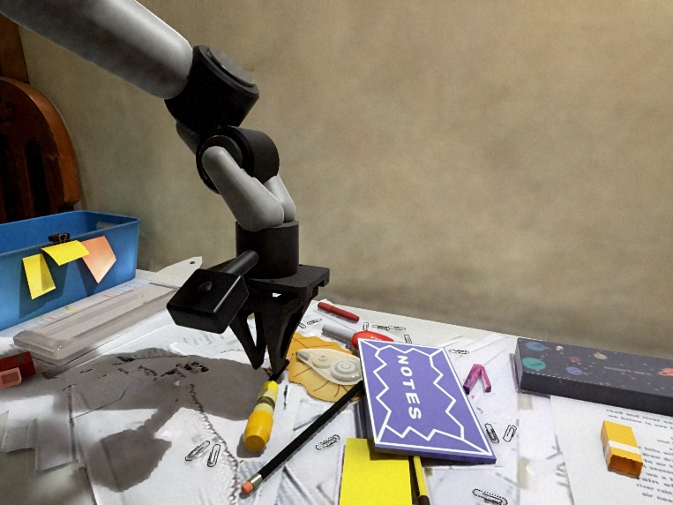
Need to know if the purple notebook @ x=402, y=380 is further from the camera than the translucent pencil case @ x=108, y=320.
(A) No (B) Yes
A
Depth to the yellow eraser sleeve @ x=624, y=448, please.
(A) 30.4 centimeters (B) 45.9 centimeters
A
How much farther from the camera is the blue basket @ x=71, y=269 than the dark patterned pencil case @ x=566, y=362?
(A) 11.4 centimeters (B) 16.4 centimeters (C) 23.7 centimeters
B
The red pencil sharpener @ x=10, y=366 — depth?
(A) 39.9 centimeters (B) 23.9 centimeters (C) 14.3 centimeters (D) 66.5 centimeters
A
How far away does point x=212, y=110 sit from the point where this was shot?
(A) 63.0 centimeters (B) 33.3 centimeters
B
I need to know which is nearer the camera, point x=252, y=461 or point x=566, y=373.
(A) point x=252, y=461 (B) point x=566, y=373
A
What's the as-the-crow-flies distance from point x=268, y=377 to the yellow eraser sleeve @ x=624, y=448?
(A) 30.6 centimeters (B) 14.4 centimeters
A
